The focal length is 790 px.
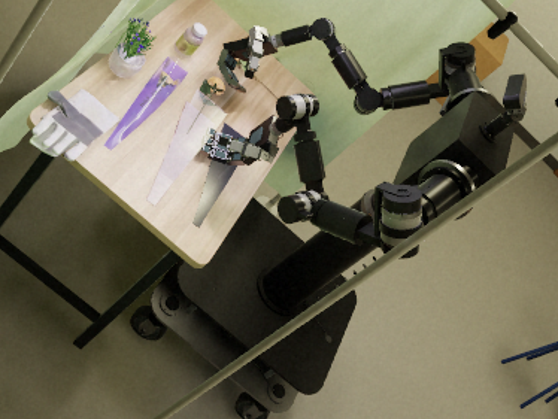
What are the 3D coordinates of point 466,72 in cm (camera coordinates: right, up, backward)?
(59.1, 43.4, -243.1)

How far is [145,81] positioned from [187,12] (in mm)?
424

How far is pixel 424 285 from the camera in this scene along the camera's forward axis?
3986 mm

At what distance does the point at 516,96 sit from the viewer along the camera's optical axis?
1.976 m

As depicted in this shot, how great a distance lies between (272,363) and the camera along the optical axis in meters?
2.608

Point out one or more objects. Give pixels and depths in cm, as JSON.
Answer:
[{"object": "purple bouquet sleeve", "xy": [164, 73], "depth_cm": 242.4}, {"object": "flower pot", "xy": [135, 58], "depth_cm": 235.5}, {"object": "pale pink bouquet sleeve", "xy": [202, 117], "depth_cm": 239.7}]

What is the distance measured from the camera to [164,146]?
2324mm

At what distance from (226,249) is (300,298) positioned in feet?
1.015

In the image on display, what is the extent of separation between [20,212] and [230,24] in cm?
98.7

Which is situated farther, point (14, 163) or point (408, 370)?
point (408, 370)

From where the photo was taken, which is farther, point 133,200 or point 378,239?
point 133,200

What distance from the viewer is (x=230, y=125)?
2546mm

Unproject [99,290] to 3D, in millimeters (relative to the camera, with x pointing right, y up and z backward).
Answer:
(-628, -282, -2850)

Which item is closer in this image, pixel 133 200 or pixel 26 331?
pixel 133 200

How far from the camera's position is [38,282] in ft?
8.947

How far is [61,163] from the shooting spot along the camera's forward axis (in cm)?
303.9

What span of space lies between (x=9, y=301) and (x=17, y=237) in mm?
243

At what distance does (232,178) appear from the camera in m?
2.424
